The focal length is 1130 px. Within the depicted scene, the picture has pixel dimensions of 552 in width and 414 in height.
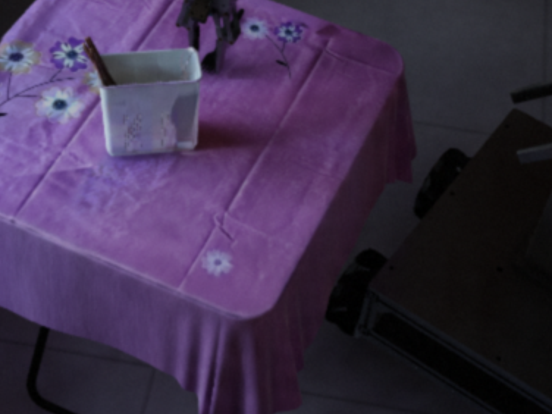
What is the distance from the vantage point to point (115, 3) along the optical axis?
1.950 meters

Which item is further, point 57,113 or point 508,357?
point 508,357

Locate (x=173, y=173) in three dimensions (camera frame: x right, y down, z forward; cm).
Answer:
(-15.6, -5.0, 173.4)

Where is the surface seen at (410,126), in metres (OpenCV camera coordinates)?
(0.247, -0.147, 2.079)

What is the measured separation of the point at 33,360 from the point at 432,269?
2.659ft

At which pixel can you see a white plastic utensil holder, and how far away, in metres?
(173, 93), 1.649 metres

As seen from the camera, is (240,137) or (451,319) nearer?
(240,137)

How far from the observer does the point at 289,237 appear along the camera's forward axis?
5.504 feet

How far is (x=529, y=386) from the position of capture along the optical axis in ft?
6.632

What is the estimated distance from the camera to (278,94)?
1849mm

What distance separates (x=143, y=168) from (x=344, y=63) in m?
0.402

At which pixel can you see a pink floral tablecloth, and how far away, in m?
(331,104), 1.844 m

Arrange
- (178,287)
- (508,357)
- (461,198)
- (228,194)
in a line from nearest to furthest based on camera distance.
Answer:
(178,287)
(228,194)
(508,357)
(461,198)

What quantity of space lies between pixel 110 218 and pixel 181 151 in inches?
6.48

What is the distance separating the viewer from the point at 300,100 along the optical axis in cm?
184.5

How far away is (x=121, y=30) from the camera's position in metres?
1.913

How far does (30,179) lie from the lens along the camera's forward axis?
1.707 metres

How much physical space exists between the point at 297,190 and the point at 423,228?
0.552 metres

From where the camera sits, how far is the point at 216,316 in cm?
159.7
